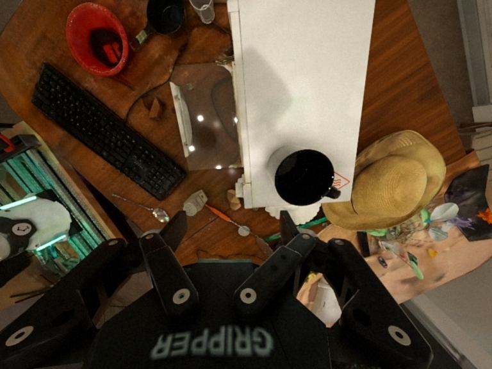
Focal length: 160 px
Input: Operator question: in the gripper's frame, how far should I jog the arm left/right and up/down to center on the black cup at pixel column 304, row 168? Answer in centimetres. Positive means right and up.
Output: (+12.5, +1.2)
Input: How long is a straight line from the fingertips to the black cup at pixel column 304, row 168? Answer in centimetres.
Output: 20.5
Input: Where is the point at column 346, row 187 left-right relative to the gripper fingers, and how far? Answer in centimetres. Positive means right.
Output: +21.7
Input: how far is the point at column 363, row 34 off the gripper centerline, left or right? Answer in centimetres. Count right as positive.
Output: +19.6
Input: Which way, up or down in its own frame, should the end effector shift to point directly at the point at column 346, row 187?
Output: down
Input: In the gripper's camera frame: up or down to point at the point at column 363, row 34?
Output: up
